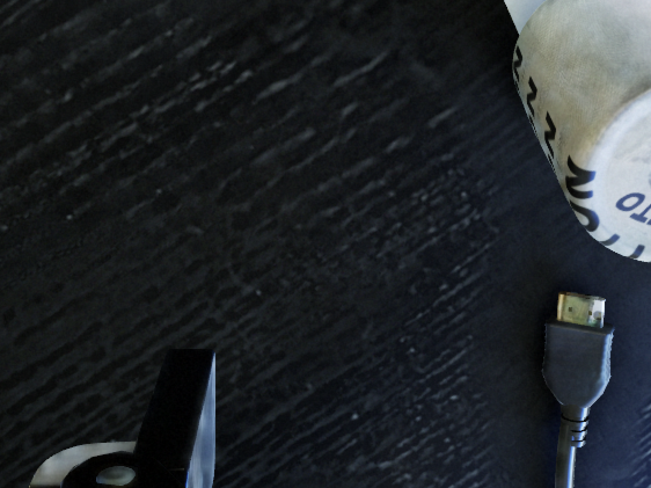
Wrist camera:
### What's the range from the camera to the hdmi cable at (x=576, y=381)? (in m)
It's roughly 0.314 meters from the lens.

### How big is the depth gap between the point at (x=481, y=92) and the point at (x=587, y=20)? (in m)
It's 0.048 meters farther away.

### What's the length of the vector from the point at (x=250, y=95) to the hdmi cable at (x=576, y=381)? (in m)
Looks like 0.134 meters.

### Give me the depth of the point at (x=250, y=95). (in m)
Estimated at 0.298 meters.

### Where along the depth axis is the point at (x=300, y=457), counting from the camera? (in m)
Roughly 0.330 meters.

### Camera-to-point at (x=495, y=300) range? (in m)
Somewhere near 0.318 meters.

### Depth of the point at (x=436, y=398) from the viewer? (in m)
Around 0.326 meters.

